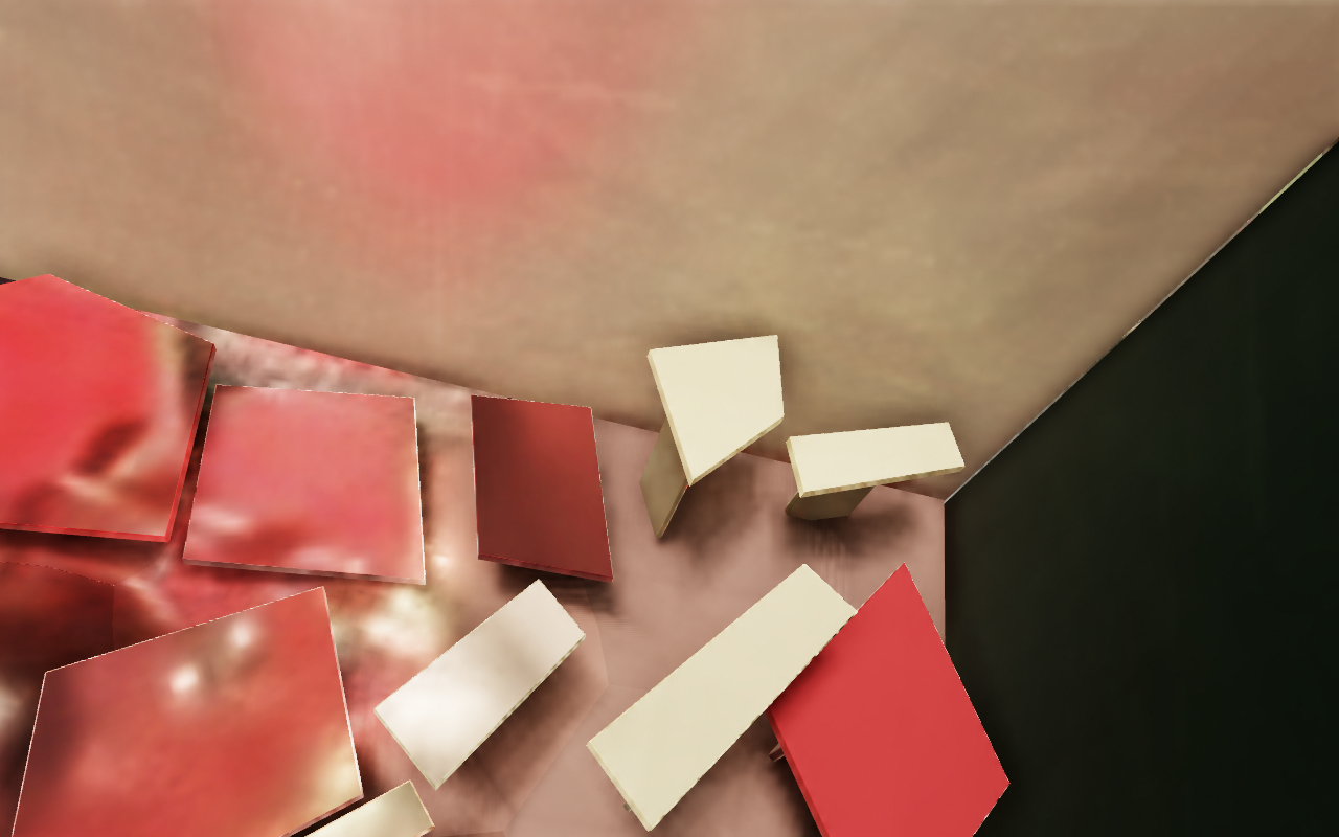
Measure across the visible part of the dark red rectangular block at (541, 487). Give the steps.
True span ≈ 2.2 cm
Edges: (475, 491), (601, 485)
Span in the image = √((601 − 475)² + (491 − 485)²) = 126 px
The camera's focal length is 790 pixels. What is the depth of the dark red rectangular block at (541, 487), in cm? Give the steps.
Distance = focal length × true span / span in the image = 790 × 2.2 / 126 = 13.8 cm
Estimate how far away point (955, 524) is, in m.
0.182
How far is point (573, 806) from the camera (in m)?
0.134
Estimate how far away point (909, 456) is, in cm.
15.0
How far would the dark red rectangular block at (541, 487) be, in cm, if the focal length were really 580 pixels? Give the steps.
Distance = focal length × true span / span in the image = 580 × 2.2 / 126 = 10.1 cm
